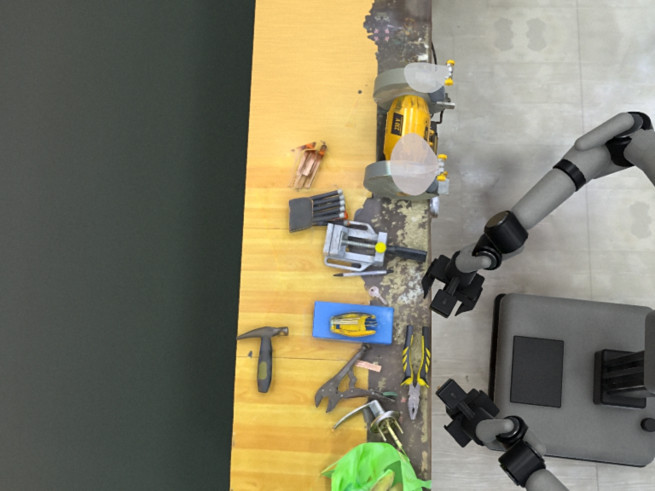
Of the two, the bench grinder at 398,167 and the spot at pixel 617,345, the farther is the spot at pixel 617,345.
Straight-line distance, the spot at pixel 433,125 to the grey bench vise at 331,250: 0.38 meters.
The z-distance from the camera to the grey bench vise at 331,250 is 1.69 meters.
